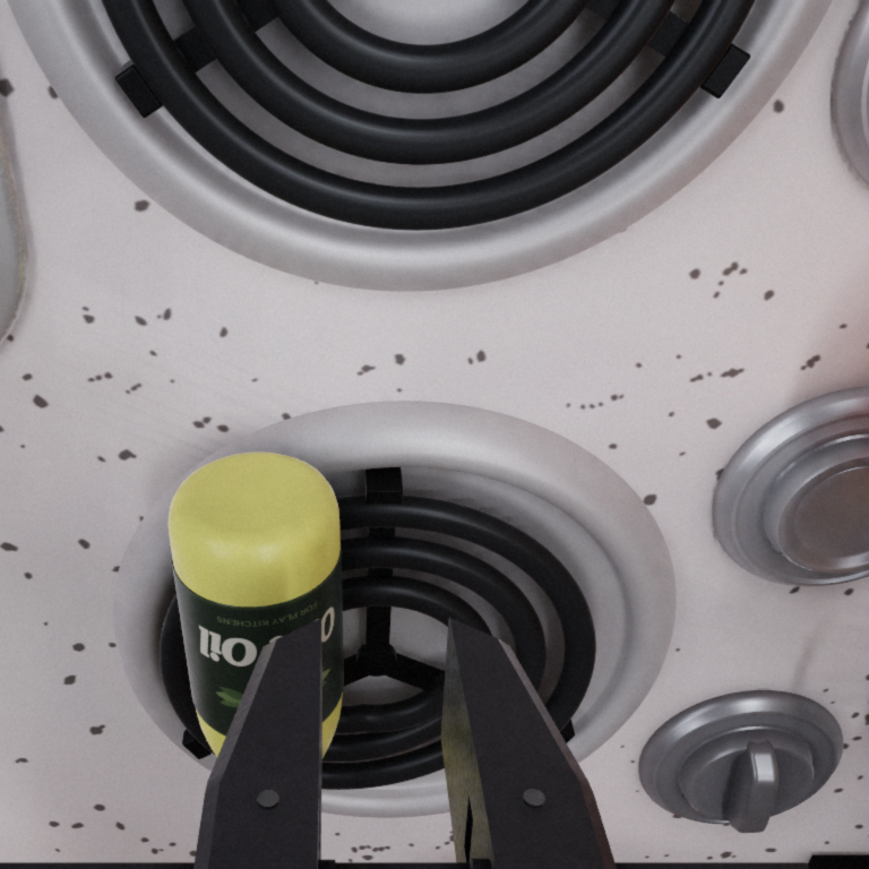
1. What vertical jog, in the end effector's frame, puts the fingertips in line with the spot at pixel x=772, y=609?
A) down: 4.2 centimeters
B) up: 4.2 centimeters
A
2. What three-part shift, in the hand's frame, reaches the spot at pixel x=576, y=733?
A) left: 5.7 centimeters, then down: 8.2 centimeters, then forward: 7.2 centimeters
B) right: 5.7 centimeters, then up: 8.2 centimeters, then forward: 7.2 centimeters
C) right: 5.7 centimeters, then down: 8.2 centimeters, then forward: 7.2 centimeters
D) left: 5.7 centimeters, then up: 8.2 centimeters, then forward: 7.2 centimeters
C
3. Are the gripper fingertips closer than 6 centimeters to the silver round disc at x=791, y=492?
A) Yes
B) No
B
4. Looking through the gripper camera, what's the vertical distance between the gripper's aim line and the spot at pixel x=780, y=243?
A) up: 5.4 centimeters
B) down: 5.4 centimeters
A
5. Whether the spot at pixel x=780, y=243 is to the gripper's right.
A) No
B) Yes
B
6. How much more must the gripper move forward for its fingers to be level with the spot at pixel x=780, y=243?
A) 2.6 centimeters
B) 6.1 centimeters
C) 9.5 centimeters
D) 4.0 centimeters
B
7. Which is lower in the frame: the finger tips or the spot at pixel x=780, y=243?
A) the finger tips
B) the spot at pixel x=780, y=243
A
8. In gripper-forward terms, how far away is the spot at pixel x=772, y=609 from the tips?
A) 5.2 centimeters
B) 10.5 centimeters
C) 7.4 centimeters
C
